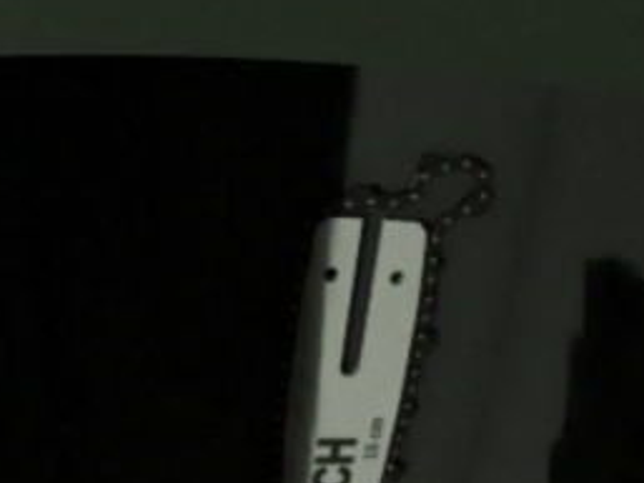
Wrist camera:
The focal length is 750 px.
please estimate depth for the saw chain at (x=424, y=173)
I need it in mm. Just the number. 210
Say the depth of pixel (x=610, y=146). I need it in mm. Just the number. 180
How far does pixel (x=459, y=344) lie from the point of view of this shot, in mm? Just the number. 239
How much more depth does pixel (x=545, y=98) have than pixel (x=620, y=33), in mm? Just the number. 123
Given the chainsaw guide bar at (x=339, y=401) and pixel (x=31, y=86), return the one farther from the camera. chainsaw guide bar at (x=339, y=401)
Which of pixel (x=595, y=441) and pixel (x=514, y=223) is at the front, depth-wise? pixel (x=595, y=441)
